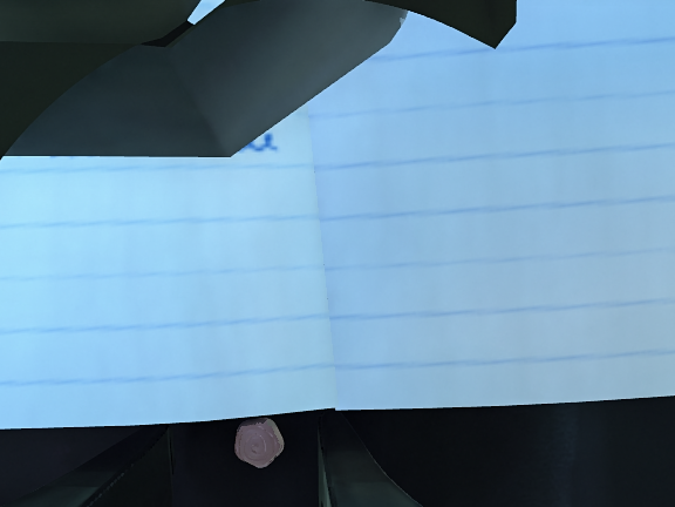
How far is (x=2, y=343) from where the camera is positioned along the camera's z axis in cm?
7.5

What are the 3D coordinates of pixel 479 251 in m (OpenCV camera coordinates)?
(0.021, 0.000, 0.081)

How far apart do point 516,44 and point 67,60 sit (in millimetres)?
76

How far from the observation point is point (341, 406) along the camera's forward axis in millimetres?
84

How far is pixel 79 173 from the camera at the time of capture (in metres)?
0.074

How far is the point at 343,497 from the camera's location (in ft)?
0.233

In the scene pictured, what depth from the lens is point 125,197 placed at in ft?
0.246

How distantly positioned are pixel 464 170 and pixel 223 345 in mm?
43

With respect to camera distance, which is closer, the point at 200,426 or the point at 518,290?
the point at 518,290

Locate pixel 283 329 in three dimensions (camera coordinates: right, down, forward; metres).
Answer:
(-0.008, 0.011, 0.081)

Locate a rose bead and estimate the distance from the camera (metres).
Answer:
(259, 450), 0.113 metres

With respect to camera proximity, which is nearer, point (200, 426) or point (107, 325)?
point (107, 325)

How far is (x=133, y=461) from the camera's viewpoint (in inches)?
3.40

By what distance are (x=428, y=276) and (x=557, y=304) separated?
19 mm

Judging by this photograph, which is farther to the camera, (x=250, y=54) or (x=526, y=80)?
(x=526, y=80)

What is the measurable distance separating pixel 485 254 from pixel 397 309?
0.60 inches

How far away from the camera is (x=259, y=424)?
11.5 centimetres

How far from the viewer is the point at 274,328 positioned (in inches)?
3.18
